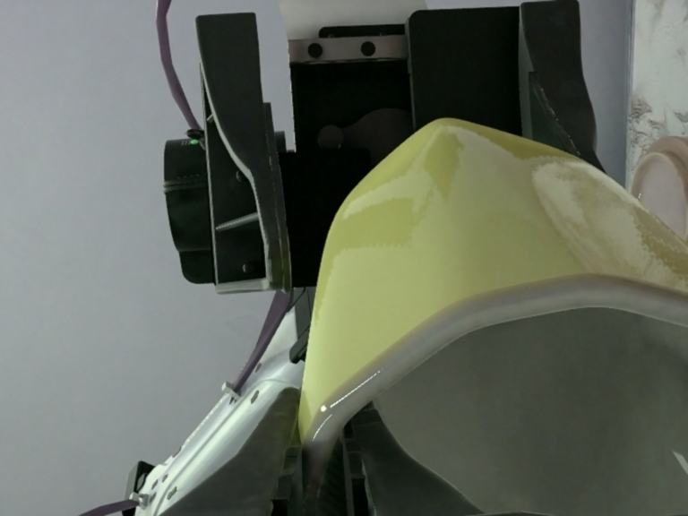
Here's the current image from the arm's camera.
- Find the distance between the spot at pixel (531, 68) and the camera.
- 26.9 cm
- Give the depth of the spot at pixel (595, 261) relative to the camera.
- 10.3 cm
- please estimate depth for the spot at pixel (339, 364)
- 11.3 cm
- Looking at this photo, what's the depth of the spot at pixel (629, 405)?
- 16.8 cm
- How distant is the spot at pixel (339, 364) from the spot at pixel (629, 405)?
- 8.6 cm
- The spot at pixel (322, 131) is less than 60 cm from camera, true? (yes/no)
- yes
